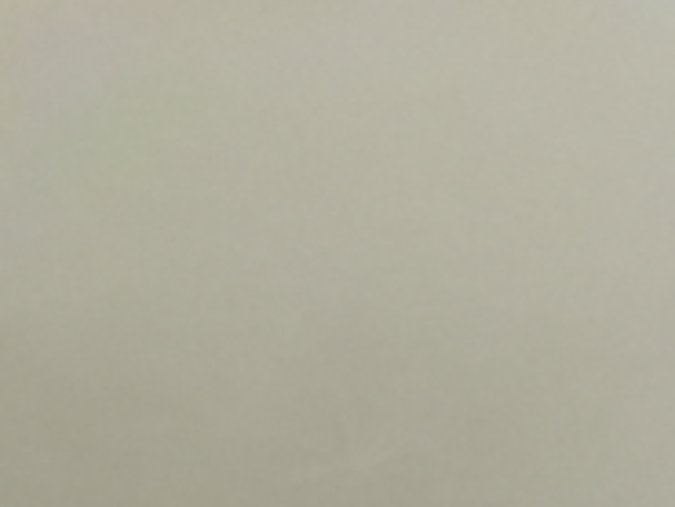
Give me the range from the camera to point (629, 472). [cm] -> I'd say 9.7 cm.
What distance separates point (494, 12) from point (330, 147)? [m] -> Roughly 0.011 m in a straight line.
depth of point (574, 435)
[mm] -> Around 96 mm.
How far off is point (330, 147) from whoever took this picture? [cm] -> Roughly 8.9 cm from the viewpoint.
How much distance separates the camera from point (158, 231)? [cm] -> I'd estimate 9.1 cm.
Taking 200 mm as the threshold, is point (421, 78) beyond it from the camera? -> Nope.
